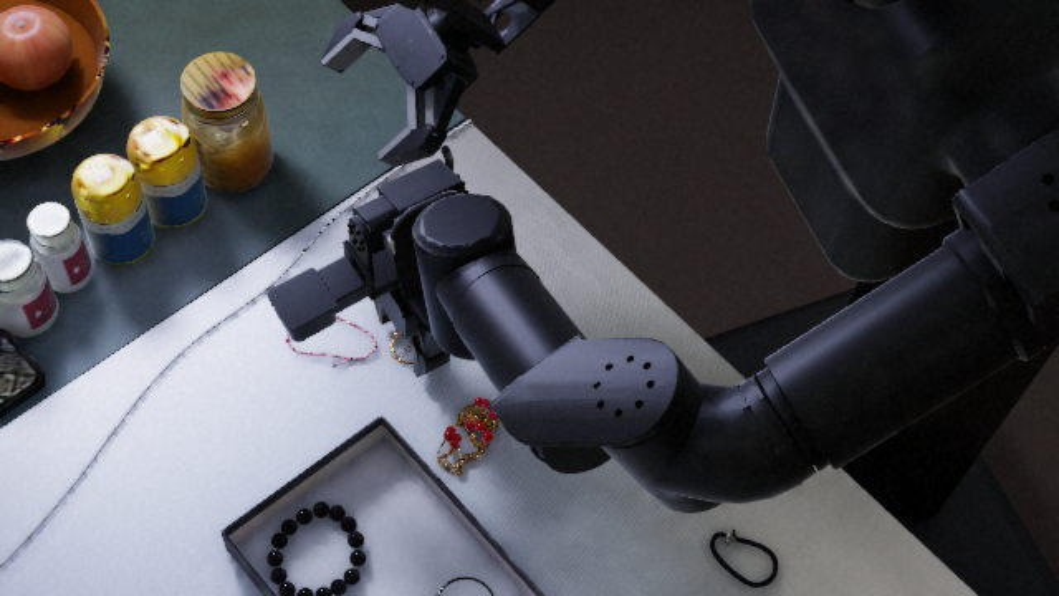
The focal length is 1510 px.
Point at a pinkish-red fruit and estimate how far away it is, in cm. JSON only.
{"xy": [42, 65], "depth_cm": 145.6}
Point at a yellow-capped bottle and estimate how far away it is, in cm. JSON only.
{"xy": [131, 237], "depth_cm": 143.9}
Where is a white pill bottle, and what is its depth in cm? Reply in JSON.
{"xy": [30, 313], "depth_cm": 139.9}
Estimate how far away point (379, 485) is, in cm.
137.1
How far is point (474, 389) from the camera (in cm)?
143.0
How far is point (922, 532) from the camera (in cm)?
197.4
